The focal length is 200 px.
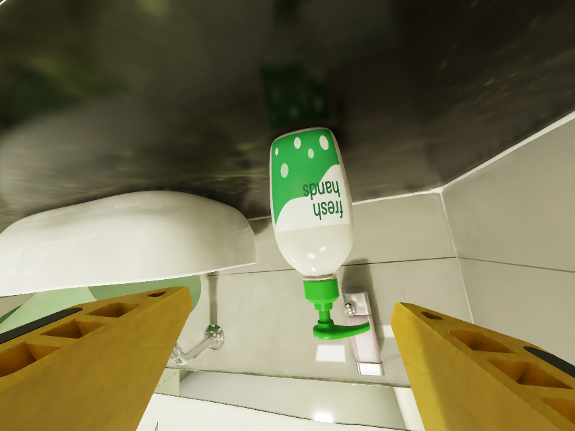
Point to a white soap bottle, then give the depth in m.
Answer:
(311, 237), 0.154 m

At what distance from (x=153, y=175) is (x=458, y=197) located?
21.34 inches

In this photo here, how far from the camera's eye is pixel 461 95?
157 mm

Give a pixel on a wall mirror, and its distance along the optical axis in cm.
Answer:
(284, 393), 50.4 cm

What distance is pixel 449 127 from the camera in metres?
0.203

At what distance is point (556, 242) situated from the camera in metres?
0.240

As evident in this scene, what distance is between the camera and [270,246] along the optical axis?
57.2 centimetres

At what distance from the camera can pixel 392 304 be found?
18.60 inches

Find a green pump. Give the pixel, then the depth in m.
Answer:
[322,298], 0.153 m

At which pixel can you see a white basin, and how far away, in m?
[62,239], 0.240 m

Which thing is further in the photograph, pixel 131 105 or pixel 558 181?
pixel 558 181

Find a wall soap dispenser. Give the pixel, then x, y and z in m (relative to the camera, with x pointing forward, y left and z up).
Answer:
(353, 294), at (0.439, -0.144, -0.176)

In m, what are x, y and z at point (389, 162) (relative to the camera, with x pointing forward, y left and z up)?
(0.278, -0.140, 0.074)

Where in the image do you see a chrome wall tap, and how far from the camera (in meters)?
[213,338], 0.561 meters

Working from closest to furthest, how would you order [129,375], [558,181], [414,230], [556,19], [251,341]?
1. [129,375]
2. [556,19]
3. [558,181]
4. [414,230]
5. [251,341]

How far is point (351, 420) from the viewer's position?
0.458 m

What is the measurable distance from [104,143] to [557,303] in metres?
0.519

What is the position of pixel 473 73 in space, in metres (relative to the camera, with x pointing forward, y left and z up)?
(0.136, -0.124, 0.096)

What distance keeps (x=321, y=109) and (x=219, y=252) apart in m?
0.234

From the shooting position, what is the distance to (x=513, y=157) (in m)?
0.276

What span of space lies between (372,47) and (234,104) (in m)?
0.090

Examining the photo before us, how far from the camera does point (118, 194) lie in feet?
0.912

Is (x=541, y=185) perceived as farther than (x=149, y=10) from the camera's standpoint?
Yes
